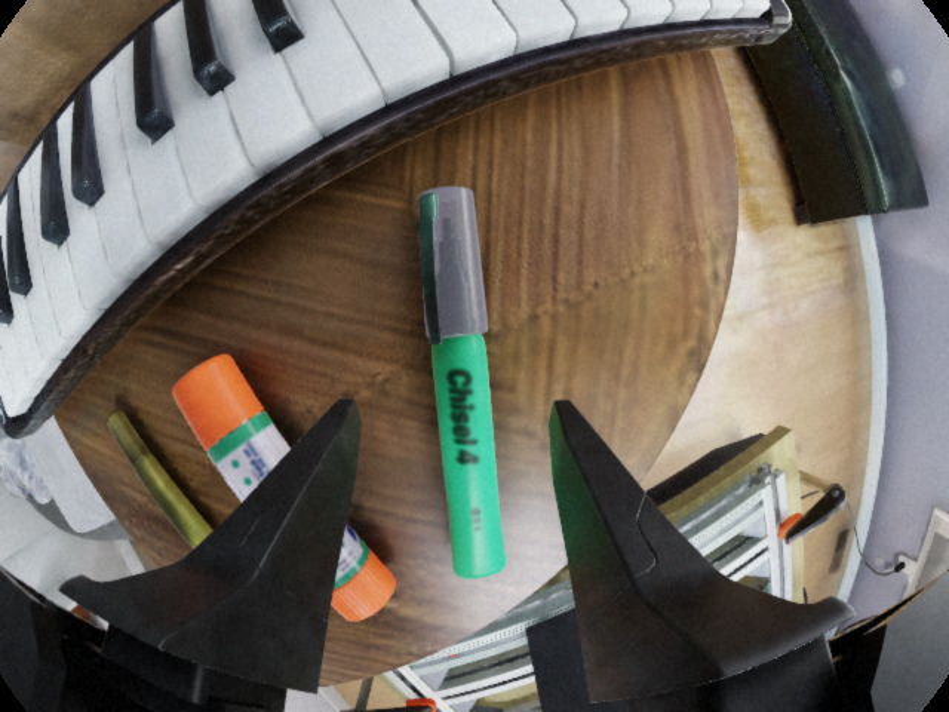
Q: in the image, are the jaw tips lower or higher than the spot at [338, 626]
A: Higher
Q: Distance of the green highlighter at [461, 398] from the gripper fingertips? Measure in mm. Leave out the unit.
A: 12
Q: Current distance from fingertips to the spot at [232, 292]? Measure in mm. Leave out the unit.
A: 92
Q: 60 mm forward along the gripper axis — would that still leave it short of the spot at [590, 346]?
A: No
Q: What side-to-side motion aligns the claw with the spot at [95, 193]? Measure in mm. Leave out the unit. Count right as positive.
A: -112
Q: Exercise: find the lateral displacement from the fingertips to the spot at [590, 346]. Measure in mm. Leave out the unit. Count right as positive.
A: +44
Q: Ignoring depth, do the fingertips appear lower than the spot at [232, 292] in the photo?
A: Yes
